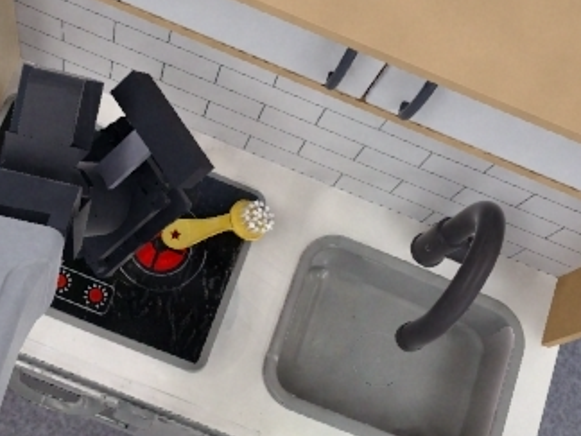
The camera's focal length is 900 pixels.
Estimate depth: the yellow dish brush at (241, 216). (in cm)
The depth is 87.4 centimetres.
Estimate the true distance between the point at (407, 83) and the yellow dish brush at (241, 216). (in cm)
About 32.0 centimetres apart.
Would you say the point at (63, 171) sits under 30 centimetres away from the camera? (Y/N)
N
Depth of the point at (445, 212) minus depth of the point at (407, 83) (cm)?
Roughly 31.0 centimetres.
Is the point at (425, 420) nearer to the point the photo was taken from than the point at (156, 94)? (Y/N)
N
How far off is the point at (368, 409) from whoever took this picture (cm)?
Looks like 93.7 centimetres.
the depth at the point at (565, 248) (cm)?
I'd estimate 88.8 centimetres.
